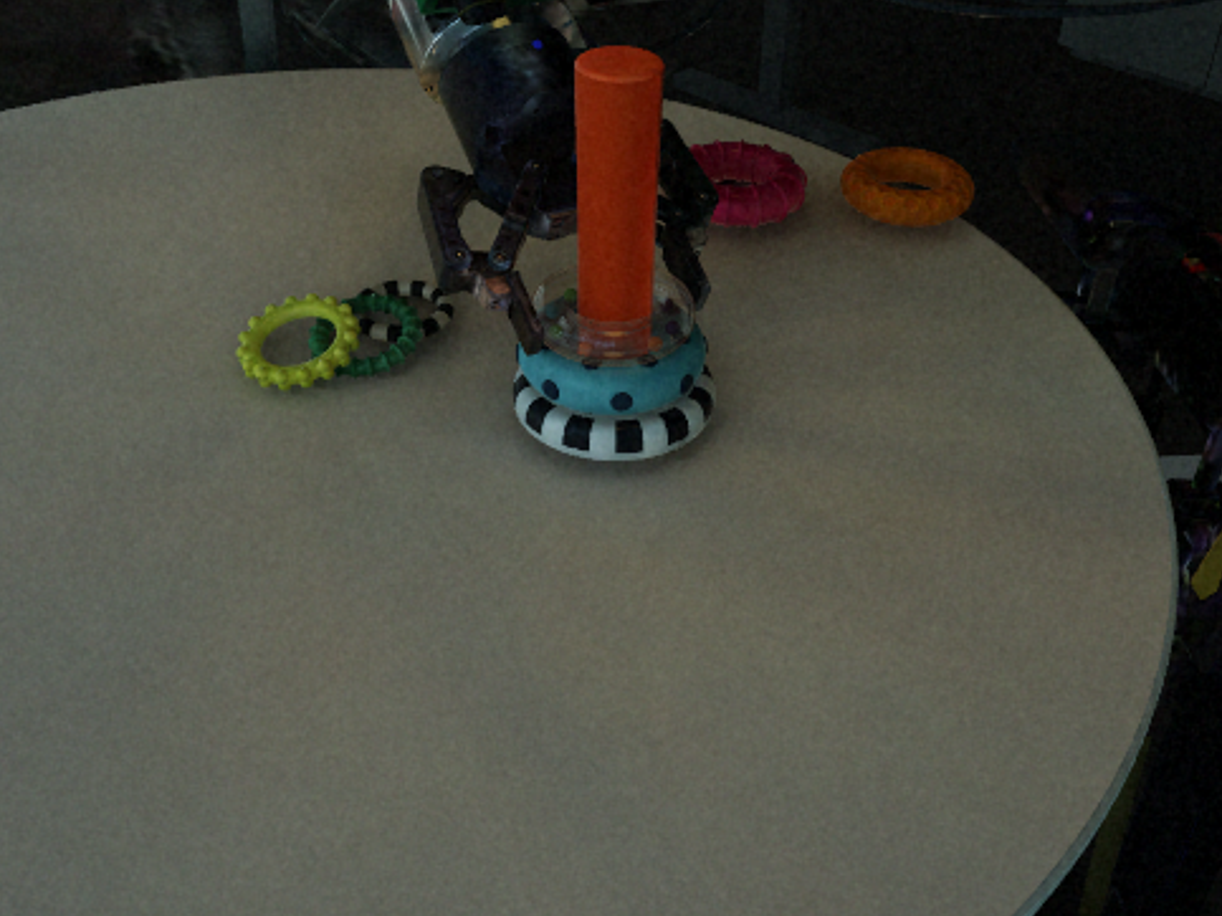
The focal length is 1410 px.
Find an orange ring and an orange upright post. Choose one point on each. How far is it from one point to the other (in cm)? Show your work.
Orange ring: pixel (932, 203), depth: about 91.2 cm
Orange upright post: pixel (611, 287), depth: about 68.1 cm
Offset in the image plane: about 22.1 cm
Depth offset = 91.2 - 68.1 = 23.1 cm
Total distance = sqrt(offset in the image plane^2 + depth offset^2) = sqrt(22.1^2 + 23.1^2) = 32.0 cm
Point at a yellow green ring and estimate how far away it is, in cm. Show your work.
Pixel: (307, 378)
Opposite edges: (240, 363), (359, 319)
Size in the image = sqrt((359 - 240)^2 + (363 - 319)^2) = 127 px
Actual size: about 6.8 cm
Distance from the camera = focal length * actual size / size in the image = 1410 * 6.8 / 127 = 75.5 cm
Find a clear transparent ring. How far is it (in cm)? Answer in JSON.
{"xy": [585, 342], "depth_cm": 67.6}
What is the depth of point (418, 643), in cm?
60.8
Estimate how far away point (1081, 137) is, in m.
1.157
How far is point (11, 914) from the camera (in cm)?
49.6
